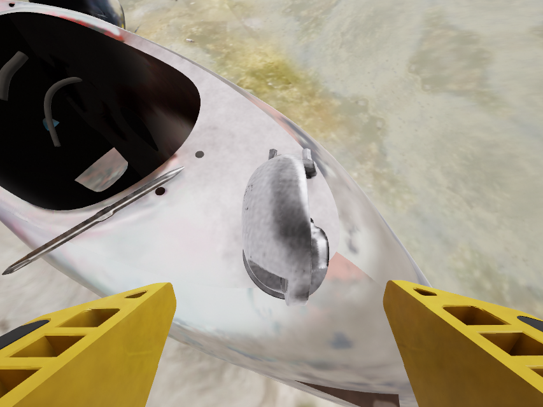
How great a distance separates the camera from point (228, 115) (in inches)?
9.44

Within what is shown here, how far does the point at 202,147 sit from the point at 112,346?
0.612ft

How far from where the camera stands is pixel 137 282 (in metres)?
0.17

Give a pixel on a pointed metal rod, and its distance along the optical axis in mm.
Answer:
(130, 198), 191 mm

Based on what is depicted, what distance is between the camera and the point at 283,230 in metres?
0.13

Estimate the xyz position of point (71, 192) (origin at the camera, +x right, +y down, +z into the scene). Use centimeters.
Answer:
(-41.4, -2.3, 49.0)

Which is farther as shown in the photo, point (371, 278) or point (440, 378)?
point (371, 278)

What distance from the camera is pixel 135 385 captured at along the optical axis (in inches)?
2.80

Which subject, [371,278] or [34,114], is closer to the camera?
[371,278]

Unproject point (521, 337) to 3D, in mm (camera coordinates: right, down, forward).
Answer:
(62, 33, 55)

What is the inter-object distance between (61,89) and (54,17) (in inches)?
5.34

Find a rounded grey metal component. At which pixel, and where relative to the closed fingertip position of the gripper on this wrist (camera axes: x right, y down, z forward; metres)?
(269, 210), offset (-0.003, -0.031, 0.038)

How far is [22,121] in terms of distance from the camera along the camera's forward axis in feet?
1.44

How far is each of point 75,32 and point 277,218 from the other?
0.46 metres

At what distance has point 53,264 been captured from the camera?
0.616ft

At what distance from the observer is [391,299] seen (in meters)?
0.09

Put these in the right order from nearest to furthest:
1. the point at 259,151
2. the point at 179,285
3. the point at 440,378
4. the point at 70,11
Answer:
the point at 440,378, the point at 179,285, the point at 259,151, the point at 70,11

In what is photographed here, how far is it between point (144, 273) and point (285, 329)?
0.11 metres

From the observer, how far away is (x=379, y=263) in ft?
0.64
